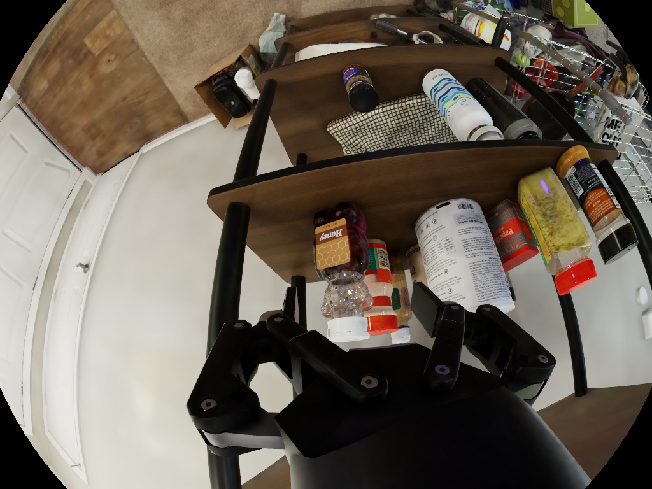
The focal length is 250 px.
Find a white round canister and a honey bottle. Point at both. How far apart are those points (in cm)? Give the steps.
White round canister: at (476, 258), depth ≈ 23.1 cm
Honey bottle: at (342, 229), depth ≈ 25.7 cm
Offset in the image plane ≈ 14.9 cm
Depth offset = 25.7 - 23.1 = 2.6 cm
Straight-line distance = sqrt(offset in the image plane^2 + depth offset^2) = sqrt(14.9^2 + 2.6^2) = 15.1 cm
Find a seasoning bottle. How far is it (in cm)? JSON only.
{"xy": [551, 222], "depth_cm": 19.0}
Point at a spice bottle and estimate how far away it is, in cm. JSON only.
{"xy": [600, 204], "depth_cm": 14.1}
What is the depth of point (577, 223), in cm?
16.7
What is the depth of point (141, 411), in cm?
51.0
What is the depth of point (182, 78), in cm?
94.1
